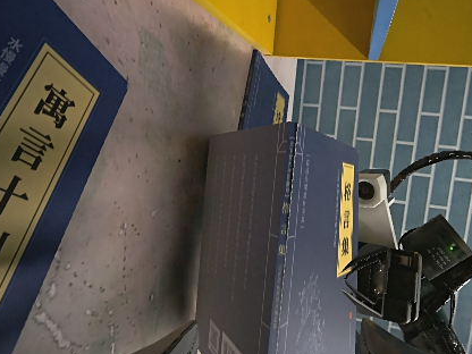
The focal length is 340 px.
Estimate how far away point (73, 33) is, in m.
0.136
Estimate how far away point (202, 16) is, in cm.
26.4
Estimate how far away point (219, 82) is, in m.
0.311
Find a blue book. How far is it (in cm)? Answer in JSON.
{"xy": [272, 304], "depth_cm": 19.0}
